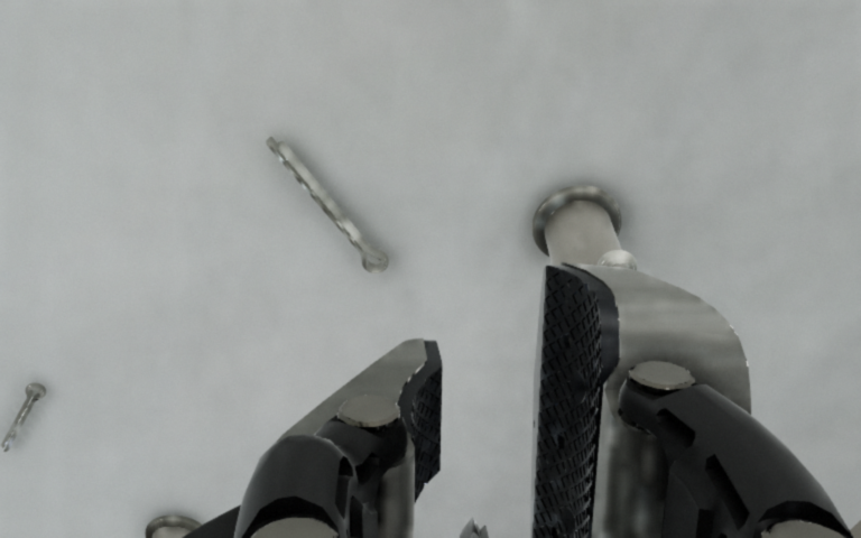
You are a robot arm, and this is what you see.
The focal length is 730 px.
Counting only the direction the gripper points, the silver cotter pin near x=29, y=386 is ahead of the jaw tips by 9.9 centimetres.
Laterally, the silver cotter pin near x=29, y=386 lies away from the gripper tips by 15.3 centimetres to the left.
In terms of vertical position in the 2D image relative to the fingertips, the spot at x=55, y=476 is further down.
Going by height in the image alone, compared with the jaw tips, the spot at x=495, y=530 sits lower.
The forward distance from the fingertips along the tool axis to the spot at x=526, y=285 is 8.9 centimetres.
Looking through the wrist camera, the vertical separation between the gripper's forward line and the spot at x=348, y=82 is 5.1 centimetres up.
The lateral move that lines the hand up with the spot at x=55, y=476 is 16.1 centimetres to the left.
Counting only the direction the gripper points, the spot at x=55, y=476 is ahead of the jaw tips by 11.8 centimetres.
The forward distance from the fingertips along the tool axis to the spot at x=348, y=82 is 6.7 centimetres.
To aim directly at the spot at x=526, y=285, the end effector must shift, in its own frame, down.
